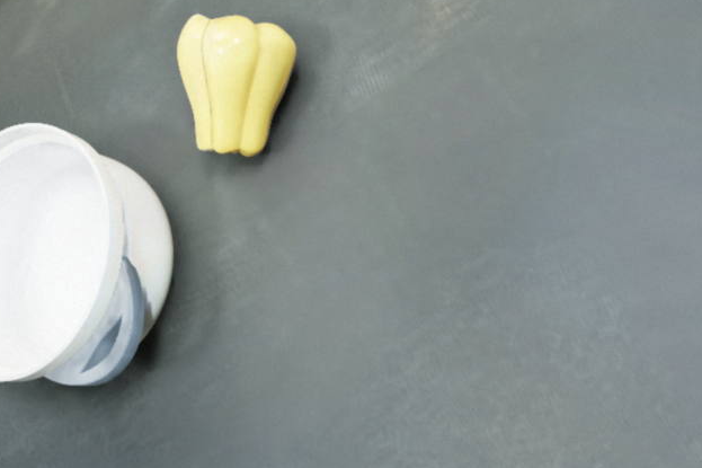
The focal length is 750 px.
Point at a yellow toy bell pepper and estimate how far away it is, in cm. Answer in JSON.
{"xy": [189, 50], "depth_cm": 31.7}
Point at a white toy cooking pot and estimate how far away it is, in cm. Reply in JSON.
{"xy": [20, 271], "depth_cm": 40.7}
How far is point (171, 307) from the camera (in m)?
0.36
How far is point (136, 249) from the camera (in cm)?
33.2
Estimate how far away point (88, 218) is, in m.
0.39
